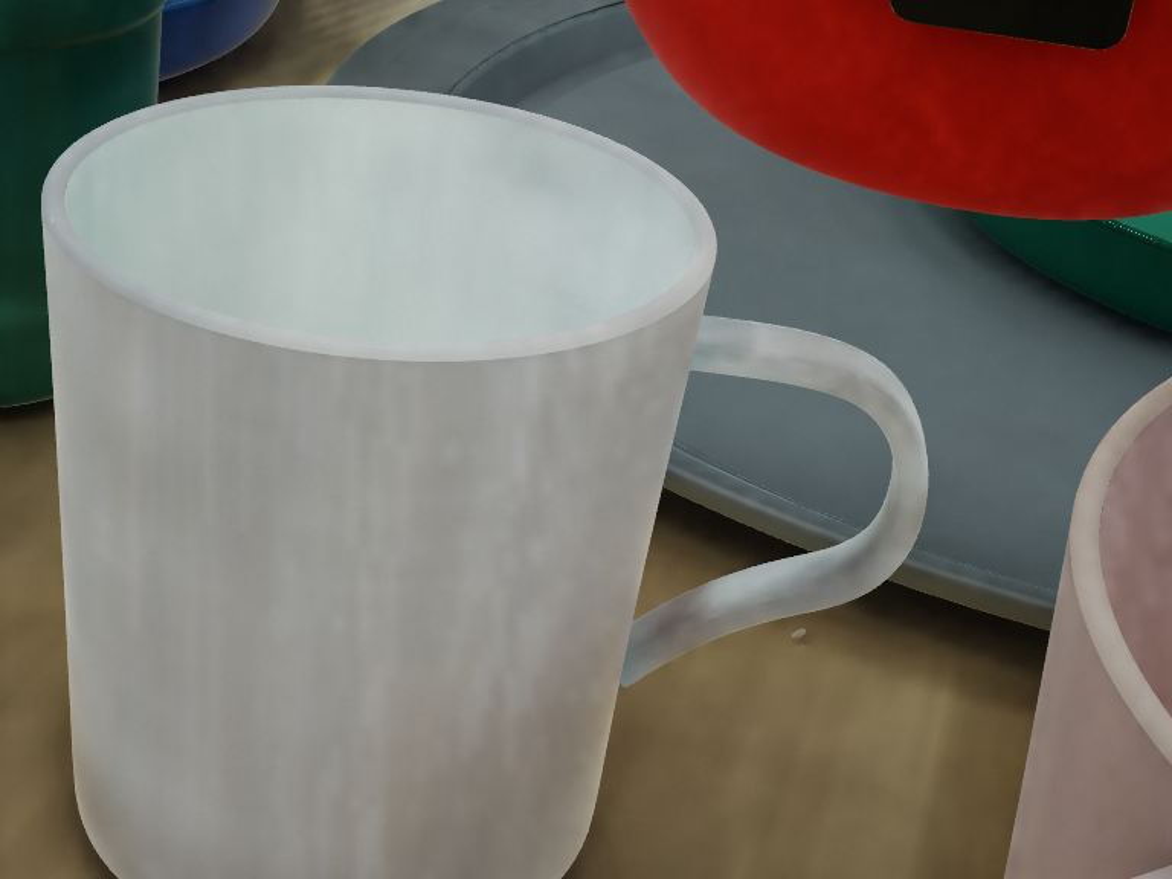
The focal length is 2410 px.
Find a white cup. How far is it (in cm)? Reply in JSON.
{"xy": [383, 540], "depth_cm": 24.2}
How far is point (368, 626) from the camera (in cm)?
24.8
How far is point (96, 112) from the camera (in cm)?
36.4
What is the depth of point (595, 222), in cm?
28.8
